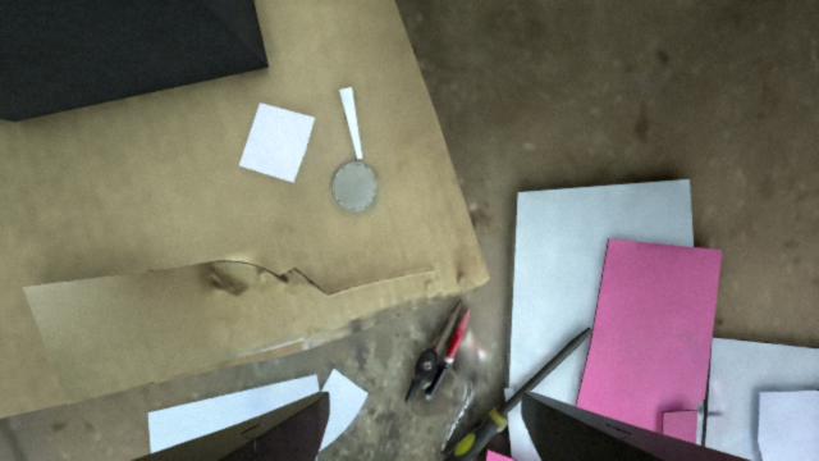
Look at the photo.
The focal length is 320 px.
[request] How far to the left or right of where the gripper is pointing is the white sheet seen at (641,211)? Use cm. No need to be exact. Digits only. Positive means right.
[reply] 14
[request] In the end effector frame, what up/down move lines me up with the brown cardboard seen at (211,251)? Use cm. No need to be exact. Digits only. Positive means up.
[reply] 5
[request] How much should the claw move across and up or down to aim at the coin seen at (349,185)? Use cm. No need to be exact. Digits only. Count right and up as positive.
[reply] (-4, 9)
